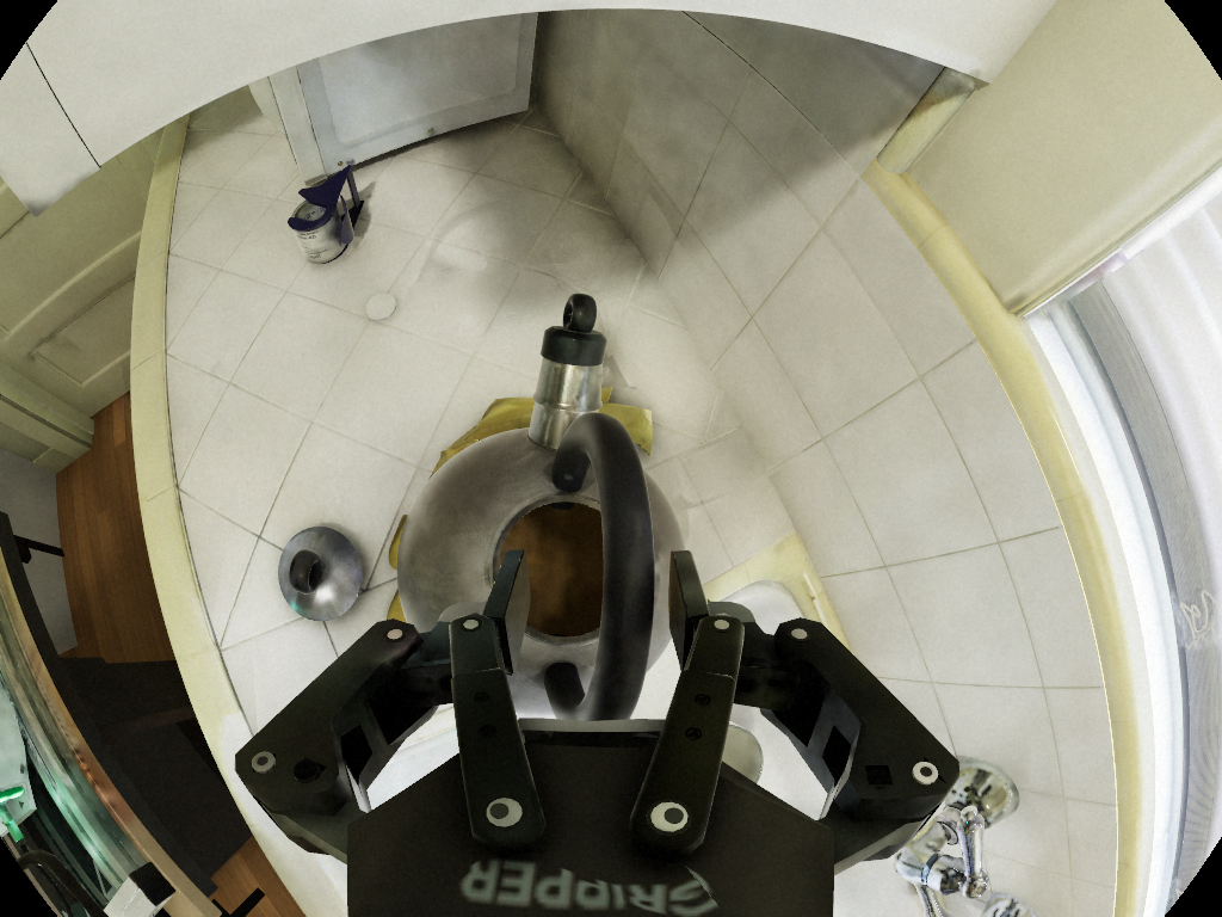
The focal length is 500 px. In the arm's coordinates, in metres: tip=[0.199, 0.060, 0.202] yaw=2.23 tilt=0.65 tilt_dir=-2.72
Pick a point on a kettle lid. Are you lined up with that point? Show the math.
Kettle lid: at (323, 568)
Spot straight below the gripper: (554, 590)
Gap right in the picture ≈ -0.179 m
Gap up in the picture ≈ 0.003 m
Picture right, in the arm's axes = (cos(yaw), sin(yaw)) = (cos(2.23), sin(2.23)) = (-0.612, 0.790)
Picture up, in the arm's axes = (-sin(yaw), cos(yaw)) = (-0.790, -0.612)
Move = gap right × picture right + gap up × picture up = -0.179 × (-0.612, 0.790) + 0.003 × (-0.790, -0.612) = (0.107, -0.143) m
New position = tip + move = (0.199, 0.060) + (0.107, -0.143) = (0.306, -0.083) m
Length of the move = √(0.107² + (-0.143)²) = 0.179 m
Lined up (within 0.02 m)? 0.179 ≥ 0.02, so no
